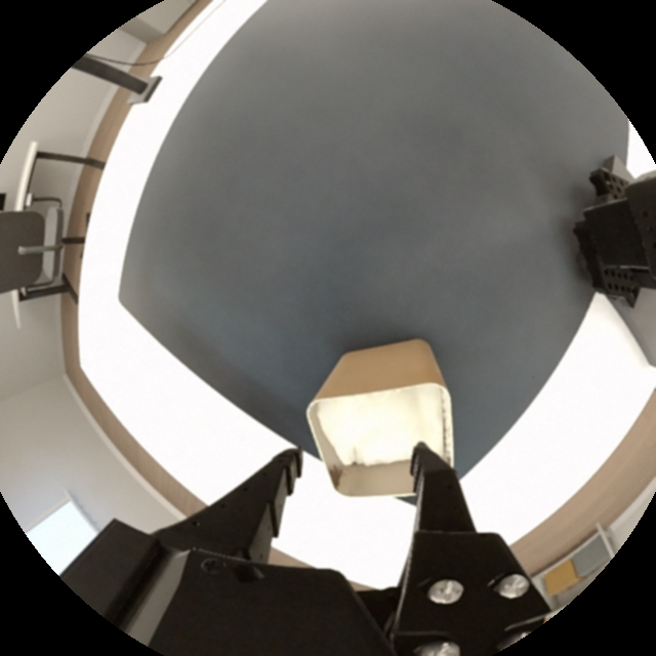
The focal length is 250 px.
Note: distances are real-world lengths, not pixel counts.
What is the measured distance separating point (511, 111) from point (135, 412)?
0.624 metres

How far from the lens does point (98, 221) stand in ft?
0.881

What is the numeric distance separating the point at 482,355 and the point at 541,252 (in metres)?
0.097

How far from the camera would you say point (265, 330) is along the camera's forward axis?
0.216m

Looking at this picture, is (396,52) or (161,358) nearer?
(396,52)

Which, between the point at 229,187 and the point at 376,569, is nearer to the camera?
the point at 229,187

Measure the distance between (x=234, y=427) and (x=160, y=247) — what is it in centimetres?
22.3

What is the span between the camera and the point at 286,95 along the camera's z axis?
162 mm

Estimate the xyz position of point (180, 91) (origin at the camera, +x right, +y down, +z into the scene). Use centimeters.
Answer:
(-19.4, -31.1, 18.6)

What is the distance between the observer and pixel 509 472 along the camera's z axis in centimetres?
18.4

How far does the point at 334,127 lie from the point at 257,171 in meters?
0.077

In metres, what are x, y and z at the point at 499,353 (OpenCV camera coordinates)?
(0.136, 0.020, 0.167)

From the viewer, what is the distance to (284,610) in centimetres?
1.5

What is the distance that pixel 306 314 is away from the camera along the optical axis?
0.203 metres

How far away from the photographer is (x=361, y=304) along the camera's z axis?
0.190 m

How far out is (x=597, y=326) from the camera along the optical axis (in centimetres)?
13.5

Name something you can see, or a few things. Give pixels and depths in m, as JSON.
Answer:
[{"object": "brown box", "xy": [377, 364], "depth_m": 0.154}]

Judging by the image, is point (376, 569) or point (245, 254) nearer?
point (245, 254)
